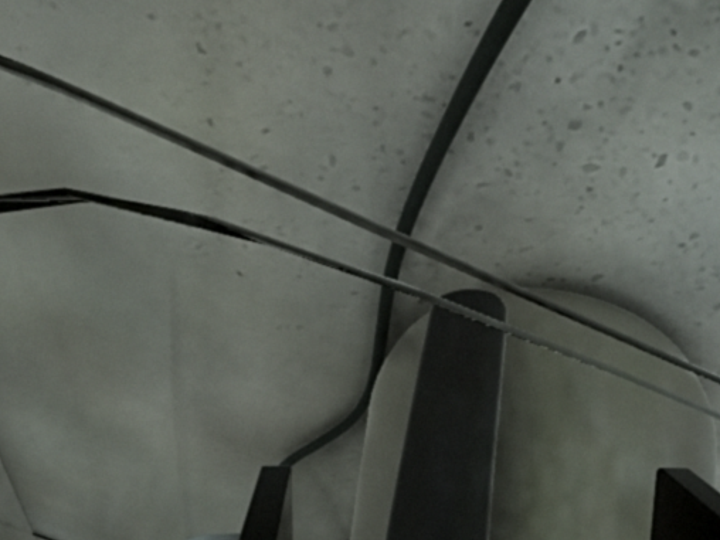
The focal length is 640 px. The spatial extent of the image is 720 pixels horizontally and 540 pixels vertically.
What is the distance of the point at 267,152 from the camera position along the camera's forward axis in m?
0.276

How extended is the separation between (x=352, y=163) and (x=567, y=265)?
0.328ft

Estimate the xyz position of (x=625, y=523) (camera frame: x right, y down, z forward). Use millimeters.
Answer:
(86, 82, 204)

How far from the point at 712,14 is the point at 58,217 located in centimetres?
29.9

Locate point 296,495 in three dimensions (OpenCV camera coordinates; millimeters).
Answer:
(-46, 166, 459)

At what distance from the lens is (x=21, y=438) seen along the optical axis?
1.694 feet

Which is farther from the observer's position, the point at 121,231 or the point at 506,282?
the point at 121,231

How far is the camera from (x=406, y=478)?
0.177 m

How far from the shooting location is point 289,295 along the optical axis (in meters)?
0.328

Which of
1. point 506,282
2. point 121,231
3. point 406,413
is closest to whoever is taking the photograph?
point 506,282

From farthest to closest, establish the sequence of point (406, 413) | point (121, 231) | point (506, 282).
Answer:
1. point (121, 231)
2. point (406, 413)
3. point (506, 282)

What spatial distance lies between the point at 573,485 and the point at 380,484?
2.85 inches

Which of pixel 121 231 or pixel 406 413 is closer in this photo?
pixel 406 413

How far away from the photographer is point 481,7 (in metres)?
0.219

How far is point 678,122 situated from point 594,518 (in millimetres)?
136

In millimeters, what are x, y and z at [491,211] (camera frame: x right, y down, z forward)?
(53, -23, 267)

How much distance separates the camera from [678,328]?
0.279 m

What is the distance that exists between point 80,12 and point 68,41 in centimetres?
1.6

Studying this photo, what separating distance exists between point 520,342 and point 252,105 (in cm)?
14.2

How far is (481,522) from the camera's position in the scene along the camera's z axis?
0.539 feet

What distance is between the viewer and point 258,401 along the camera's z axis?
39.5 centimetres

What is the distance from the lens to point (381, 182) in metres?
0.271
